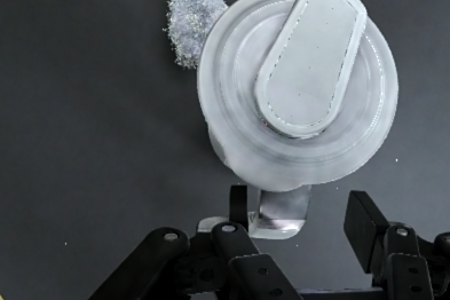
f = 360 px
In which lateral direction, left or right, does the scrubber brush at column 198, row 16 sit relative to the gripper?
Left.

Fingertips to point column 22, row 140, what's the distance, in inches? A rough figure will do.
14 inches.

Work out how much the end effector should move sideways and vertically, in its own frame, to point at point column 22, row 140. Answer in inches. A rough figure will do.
Left 11 inches, then down 1 inch.

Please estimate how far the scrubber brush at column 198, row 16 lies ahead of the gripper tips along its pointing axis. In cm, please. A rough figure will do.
20 centimetres.

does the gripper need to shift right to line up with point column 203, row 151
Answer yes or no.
No.

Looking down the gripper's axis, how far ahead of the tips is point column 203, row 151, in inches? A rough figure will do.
8 inches.

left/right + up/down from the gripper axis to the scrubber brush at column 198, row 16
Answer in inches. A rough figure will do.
Left 2 inches, then up 4 inches.

